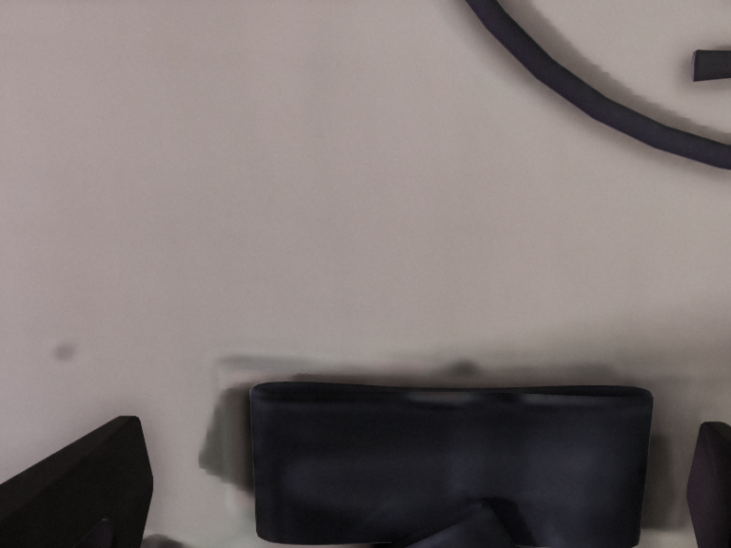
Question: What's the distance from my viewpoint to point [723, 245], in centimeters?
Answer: Somewhere near 10.9 cm.

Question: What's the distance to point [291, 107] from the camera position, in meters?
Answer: It's about 0.108 m away.

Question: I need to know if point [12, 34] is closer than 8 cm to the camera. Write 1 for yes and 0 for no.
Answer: 0

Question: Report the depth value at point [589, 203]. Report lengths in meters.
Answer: Looks like 0.109 m.

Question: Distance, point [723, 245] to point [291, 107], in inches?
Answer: It comes to 2.5 in.

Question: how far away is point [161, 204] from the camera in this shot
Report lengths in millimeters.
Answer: The camera is 113 mm from point [161, 204].

